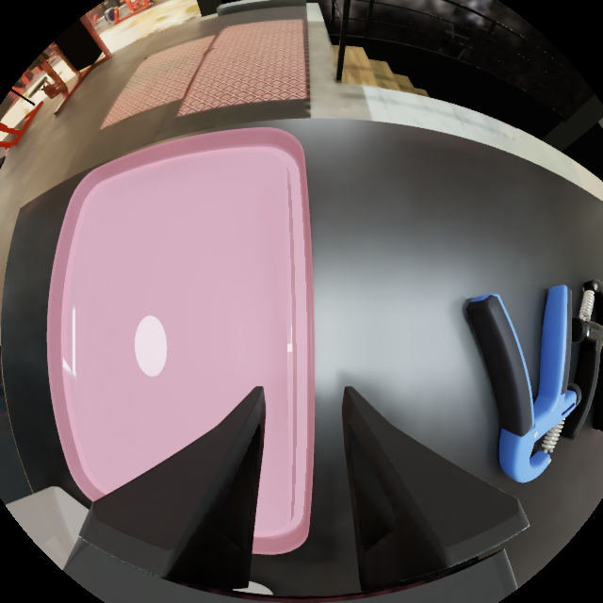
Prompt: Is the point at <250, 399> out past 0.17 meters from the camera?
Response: No.

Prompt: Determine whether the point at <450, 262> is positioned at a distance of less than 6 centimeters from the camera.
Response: No.

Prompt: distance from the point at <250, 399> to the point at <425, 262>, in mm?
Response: 117 millimeters.

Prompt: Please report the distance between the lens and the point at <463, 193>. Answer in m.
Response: 0.135 meters.

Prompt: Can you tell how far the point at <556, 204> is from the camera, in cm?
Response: 13.5 centimeters.

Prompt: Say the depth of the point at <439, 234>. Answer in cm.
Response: 13.2 centimeters.

